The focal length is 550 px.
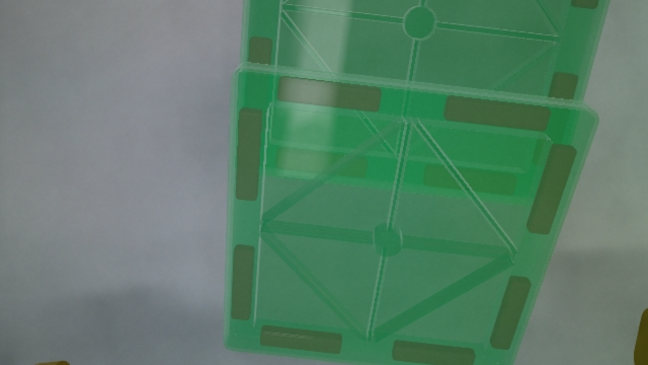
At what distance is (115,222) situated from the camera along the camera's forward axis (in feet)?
0.454

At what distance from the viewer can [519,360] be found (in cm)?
14.8

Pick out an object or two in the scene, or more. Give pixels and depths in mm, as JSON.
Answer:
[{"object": "green tile", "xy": [360, 186], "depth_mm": 119}]

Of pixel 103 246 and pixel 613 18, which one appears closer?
pixel 613 18

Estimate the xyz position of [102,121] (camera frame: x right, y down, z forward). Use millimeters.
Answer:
(-52, -14, 130)

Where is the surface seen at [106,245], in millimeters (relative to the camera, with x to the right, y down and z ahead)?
(-56, 16, 140)

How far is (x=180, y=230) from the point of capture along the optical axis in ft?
0.454

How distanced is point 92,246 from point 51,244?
11 millimetres

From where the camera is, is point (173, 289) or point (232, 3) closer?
point (232, 3)

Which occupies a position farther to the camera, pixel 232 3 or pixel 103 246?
pixel 103 246

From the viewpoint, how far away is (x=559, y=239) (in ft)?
0.447

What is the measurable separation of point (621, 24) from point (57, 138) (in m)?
0.131

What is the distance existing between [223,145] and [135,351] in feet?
0.214

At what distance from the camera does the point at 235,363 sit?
15.1 centimetres

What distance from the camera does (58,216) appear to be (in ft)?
0.453

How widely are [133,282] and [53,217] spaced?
0.085 ft

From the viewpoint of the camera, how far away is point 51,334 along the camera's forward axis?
15.0cm

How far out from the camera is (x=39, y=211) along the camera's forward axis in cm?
13.8
